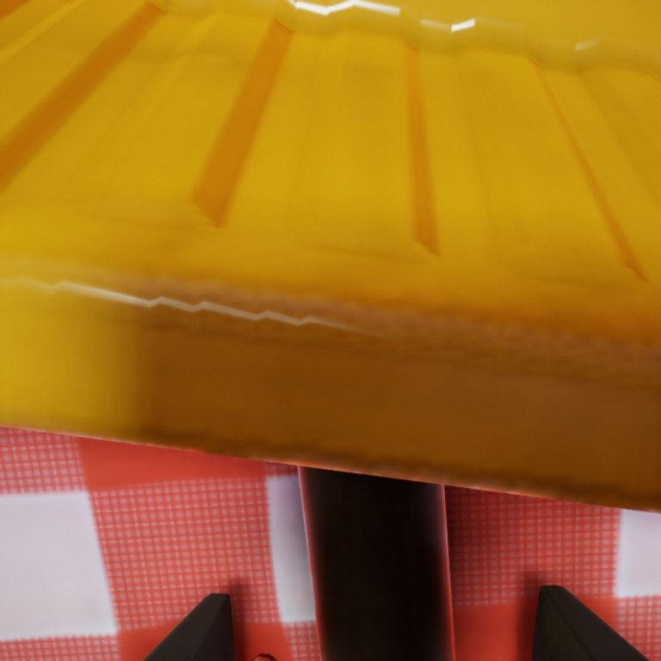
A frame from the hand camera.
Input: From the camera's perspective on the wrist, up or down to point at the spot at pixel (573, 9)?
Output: Up
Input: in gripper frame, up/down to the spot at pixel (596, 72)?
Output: 0.072 m up
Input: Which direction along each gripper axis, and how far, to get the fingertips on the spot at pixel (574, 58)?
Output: 0.022 m right / 0.073 m up / 0.017 m forward
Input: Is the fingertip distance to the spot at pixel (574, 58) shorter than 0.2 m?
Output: Yes
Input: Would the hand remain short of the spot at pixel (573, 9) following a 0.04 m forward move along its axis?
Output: No
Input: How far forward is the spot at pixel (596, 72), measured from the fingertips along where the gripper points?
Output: Around 0.014 m
